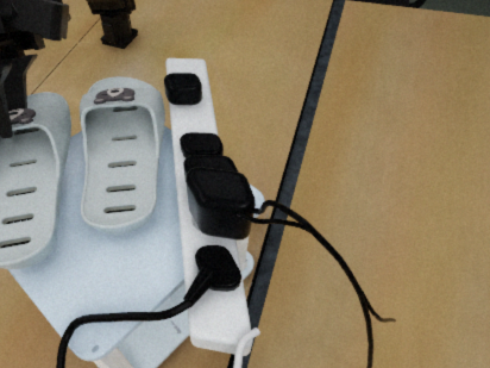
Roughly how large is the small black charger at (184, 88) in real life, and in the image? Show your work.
Real span ~ 4.2 cm
Edge pixels: (165, 88), (202, 88)
Apparent span = 202 - 165 = 37 px
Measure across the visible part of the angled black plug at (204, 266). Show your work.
Real span ~ 3.6 cm
Edge pixels: (198, 250), (213, 290)
Apparent span = sqrt((213 - 198)**2 + (290 - 250)**2) = 43 px
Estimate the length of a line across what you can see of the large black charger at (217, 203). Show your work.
Real span ~ 6.1 cm
Edge pixels: (213, 236), (223, 170)
Apparent span = sqrt((223 - 213)**2 + (236 - 170)**2) = 67 px
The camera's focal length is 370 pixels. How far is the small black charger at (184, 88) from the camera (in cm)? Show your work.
Distance from the camera = focal length * real span / apparent span = 370 * 4.2 / 37 = 42.0 cm
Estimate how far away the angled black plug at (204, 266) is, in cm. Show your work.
Distance from the camera = focal length * real span / apparent span = 370 * 3.6 / 43 = 31.0 cm
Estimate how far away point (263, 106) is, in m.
0.711
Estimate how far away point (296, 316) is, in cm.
48.4
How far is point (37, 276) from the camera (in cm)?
36.5
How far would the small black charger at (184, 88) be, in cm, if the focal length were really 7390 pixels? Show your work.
Distance from the camera = focal length * real span / apparent span = 7390 * 4.2 / 37 = 838.9 cm
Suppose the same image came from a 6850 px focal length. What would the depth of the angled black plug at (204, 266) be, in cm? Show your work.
Distance from the camera = focal length * real span / apparent span = 6850 * 3.6 / 43 = 573.5 cm
